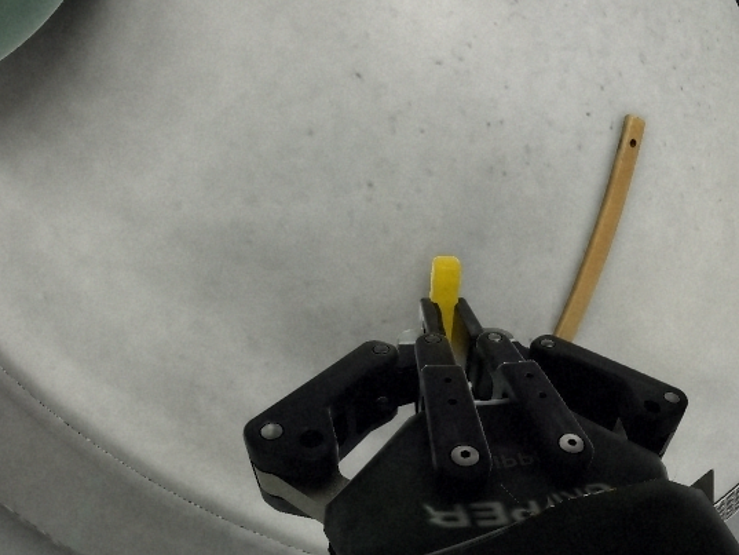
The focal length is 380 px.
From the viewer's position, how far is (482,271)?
199 mm

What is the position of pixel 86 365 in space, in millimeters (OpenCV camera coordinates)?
(-207, 62, 218)

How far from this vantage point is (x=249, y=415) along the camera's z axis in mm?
240

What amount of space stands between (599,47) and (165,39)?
0.212 metres

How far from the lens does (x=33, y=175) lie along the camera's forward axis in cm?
15.6

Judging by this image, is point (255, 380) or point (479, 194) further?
point (255, 380)

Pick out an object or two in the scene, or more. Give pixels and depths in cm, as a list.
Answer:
- utensil (617, 186): 17.1 cm

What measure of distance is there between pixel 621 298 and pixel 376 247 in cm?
16.7

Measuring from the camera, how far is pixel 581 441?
70 millimetres

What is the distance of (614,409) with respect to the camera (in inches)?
4.19

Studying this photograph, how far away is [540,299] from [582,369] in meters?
0.110

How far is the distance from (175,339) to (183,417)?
0.240 feet

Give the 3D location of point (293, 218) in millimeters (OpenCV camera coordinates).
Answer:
(-37, -29, 181)

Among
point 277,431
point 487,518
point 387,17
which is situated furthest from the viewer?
point 387,17

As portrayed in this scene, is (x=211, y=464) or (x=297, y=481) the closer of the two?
(x=297, y=481)

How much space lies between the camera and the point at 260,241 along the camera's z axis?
18.5 cm

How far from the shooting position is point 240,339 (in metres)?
0.212

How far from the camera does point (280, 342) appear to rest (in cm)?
21.3
